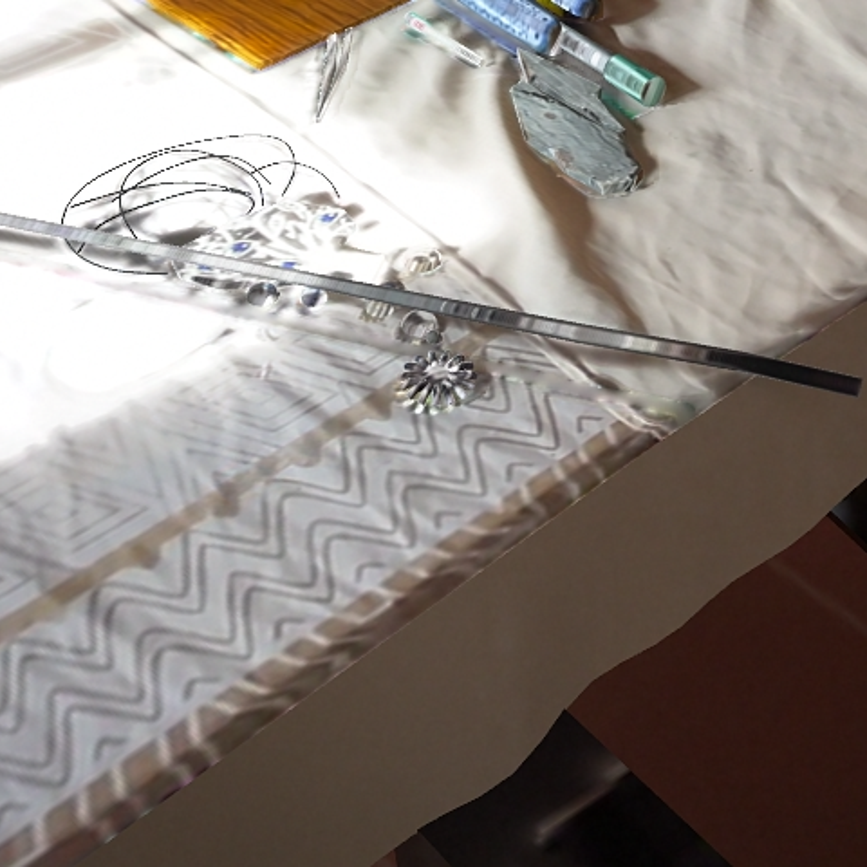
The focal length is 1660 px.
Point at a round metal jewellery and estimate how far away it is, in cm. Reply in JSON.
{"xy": [418, 378], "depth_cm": 74.2}
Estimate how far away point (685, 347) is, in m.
0.73
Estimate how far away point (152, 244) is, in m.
0.78
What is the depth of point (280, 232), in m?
0.81
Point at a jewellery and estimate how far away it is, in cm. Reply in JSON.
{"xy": [324, 242], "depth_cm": 80.9}
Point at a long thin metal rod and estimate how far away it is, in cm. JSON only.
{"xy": [172, 253], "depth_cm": 78.0}
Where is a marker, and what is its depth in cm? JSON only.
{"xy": [578, 49], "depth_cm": 92.1}
